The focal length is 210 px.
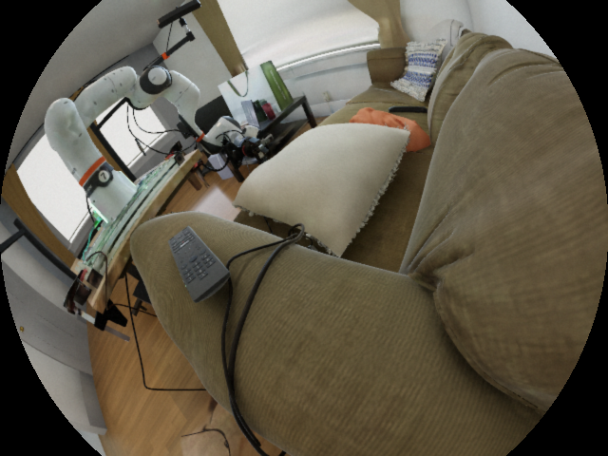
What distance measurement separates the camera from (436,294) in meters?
0.126

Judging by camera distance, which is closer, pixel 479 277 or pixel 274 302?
pixel 479 277

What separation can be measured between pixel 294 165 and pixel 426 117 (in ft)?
2.554

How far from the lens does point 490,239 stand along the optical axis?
0.077m

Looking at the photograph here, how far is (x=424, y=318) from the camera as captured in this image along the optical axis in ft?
0.435

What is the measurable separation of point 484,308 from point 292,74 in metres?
2.651

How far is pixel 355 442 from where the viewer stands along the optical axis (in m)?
0.077

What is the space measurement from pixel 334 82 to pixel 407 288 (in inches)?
94.73

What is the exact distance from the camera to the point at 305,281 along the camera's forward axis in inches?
7.46

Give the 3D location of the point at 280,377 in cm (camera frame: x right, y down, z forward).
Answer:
(-1.7, 10.8, 12.4)

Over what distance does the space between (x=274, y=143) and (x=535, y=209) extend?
6.136 ft

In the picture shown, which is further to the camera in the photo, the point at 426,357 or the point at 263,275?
the point at 263,275

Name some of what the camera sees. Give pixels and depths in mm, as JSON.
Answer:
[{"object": "black cable", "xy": [246, 306], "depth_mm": 174}, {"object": "white pillow", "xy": [338, 195], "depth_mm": 457}, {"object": "woven pillow", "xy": [429, 65], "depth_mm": 794}, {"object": "remote", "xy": [203, 269], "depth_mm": 189}]

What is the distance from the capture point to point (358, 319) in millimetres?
145

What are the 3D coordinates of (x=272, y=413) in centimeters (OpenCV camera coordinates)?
(-2.4, 13.8, 11.1)

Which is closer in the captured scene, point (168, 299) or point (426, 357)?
point (426, 357)

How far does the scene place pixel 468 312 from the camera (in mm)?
80

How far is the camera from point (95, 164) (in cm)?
34.8
